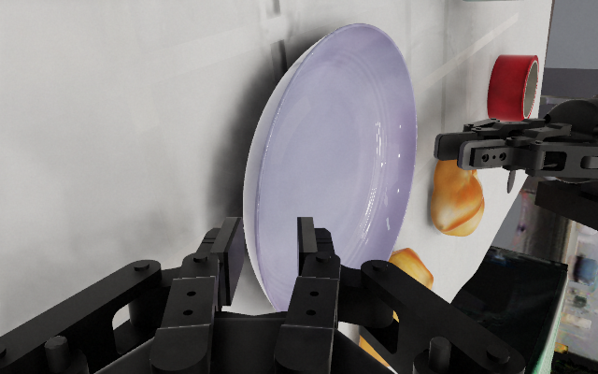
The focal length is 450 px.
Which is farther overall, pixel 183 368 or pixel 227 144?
pixel 227 144

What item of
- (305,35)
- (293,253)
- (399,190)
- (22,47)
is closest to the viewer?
(22,47)

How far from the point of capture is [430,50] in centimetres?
43.2

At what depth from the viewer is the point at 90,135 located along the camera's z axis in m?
0.17

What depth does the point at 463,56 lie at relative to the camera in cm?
51.5

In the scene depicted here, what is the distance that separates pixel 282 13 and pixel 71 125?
0.14 metres

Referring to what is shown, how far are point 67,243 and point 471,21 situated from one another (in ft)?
1.61

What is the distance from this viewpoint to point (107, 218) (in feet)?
0.61

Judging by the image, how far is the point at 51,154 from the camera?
16.4cm

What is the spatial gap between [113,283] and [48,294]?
0.05 metres

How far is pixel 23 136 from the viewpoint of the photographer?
0.15m

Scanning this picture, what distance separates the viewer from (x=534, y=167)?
1.115ft

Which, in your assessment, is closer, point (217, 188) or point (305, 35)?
point (217, 188)

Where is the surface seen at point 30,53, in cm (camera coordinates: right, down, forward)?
(-9.1, -4.5, 15.2)

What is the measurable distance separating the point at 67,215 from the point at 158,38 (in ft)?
0.27

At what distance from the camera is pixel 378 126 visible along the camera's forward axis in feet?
1.17

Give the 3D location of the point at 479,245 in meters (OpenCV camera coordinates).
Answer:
(0.306, 0.099, 0.760)
